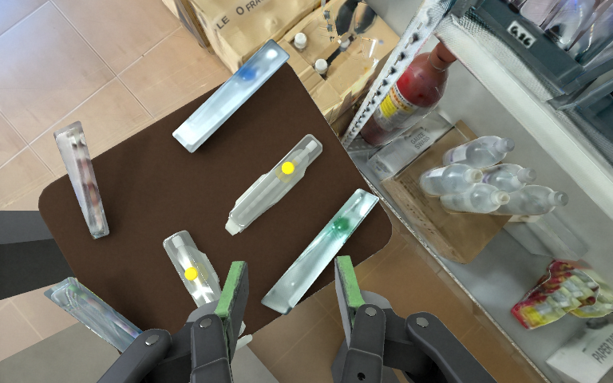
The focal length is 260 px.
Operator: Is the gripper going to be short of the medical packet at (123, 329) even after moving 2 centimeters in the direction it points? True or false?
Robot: True
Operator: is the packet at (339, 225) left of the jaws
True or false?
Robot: False
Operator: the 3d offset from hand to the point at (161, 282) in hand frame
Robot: 13.1 centimeters left; 7.7 centimeters down; 8.8 centimeters forward
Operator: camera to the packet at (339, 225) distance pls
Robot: 24.6 centimeters
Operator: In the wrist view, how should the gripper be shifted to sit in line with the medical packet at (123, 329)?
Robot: 15.2 centimeters left; 9.8 centimeters down
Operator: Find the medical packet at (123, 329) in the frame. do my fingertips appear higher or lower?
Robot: Higher
